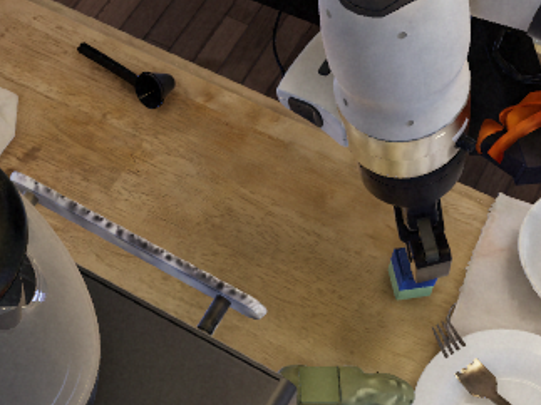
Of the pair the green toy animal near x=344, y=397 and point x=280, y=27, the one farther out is point x=280, y=27.
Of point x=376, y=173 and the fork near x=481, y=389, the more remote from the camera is the fork near x=481, y=389.
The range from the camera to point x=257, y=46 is 225.4 cm.
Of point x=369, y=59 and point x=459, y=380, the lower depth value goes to point x=369, y=59.
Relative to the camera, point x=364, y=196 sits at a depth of 99.5 cm.
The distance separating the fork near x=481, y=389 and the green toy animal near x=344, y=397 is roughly 12.7 cm.
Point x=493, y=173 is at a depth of 211.8 cm.
